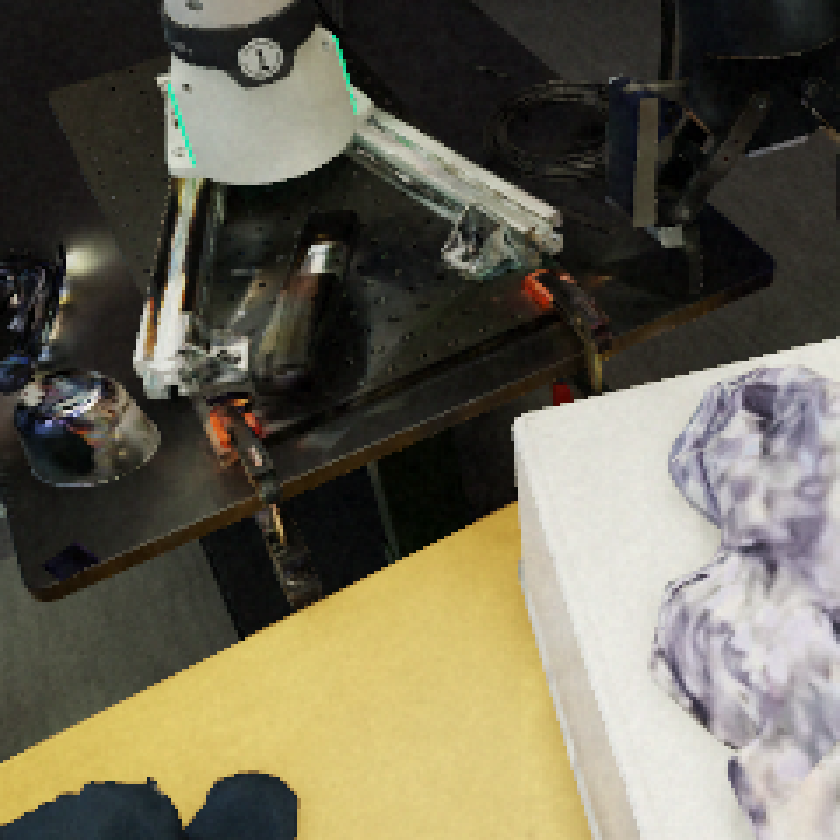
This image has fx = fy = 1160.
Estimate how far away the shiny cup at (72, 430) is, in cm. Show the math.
True span ~ 7.9 cm
Opposite edges: (25, 449), (136, 405)
Span in pixels = sqrt((136 - 25)**2 + (449 - 405)**2) = 119 px
Depth = focal length * true span / span in pixels = 1160 * 7.9 / 119 = 77.0 cm
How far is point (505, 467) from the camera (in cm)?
189.9
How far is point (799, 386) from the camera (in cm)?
64.0
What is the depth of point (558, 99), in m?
1.147
